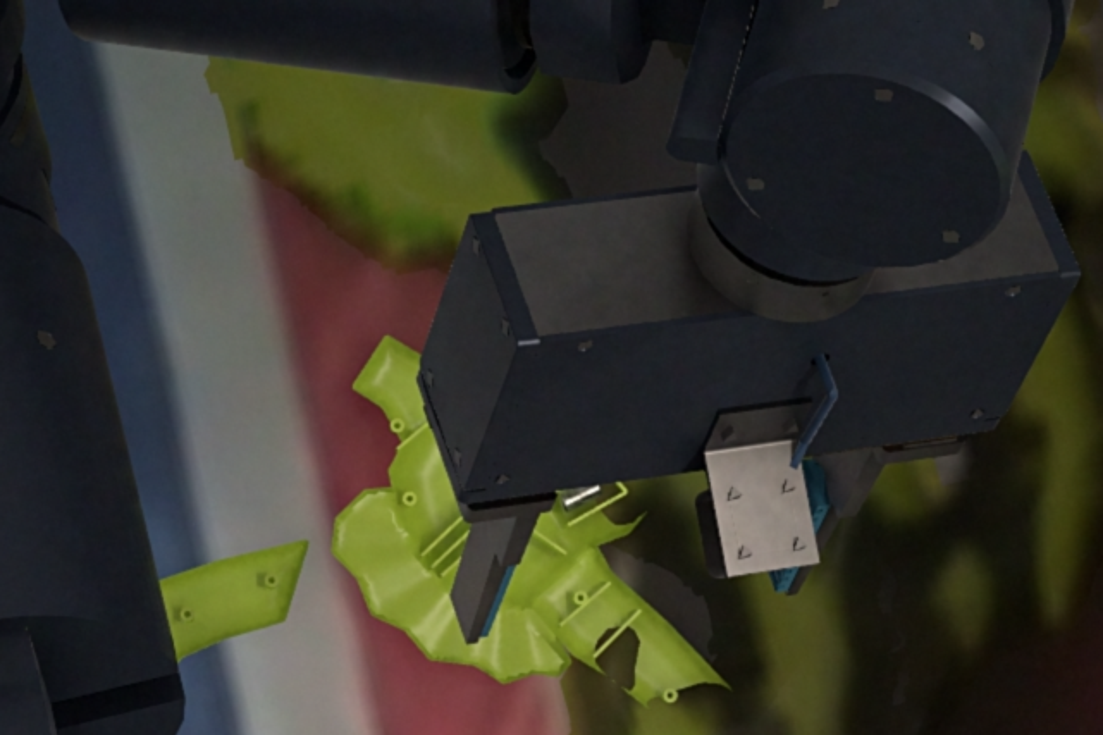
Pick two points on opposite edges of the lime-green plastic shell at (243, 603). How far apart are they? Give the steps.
Physical size: about 3.1 cm
Opposite edges: (227, 557), (253, 631)
Size in pixels = sqrt((253 - 227)^2 + (631 - 557)^2) = 78 px
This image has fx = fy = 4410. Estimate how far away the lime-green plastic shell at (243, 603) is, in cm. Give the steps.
Distance = focal length * physical size / size in pixels = 4410 * 3.1 / 78 = 175.3 cm
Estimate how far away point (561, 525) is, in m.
1.746
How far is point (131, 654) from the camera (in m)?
0.972
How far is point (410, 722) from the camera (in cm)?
174.0
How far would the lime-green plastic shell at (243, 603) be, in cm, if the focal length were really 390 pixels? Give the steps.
Distance = focal length * physical size / size in pixels = 390 * 3.1 / 78 = 15.5 cm
